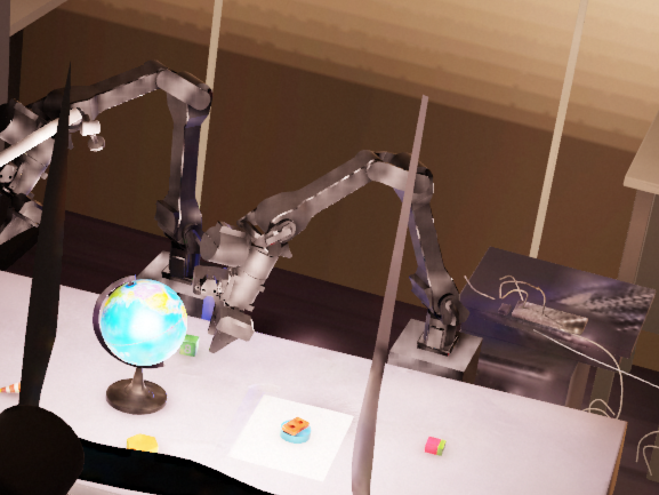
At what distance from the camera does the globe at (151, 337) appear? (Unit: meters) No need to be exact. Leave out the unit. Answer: 3.0
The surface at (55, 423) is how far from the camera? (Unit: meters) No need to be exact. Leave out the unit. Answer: 2.3
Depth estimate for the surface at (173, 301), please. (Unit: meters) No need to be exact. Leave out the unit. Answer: 3.1
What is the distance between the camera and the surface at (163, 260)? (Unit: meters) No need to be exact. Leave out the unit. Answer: 3.6
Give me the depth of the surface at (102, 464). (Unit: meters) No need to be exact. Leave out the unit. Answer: 2.6
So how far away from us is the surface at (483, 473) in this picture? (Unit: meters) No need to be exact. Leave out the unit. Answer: 3.1
